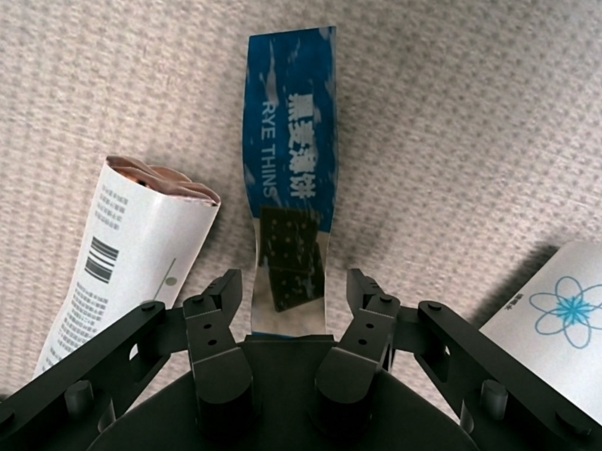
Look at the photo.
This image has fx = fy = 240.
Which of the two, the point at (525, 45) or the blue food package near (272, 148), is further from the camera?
the point at (525, 45)
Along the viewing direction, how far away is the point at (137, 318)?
0.090 m
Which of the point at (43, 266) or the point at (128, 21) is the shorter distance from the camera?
the point at (128, 21)
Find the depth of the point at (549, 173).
0.164 m
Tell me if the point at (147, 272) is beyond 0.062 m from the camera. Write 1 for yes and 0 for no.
1
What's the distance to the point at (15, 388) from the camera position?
0.193 m
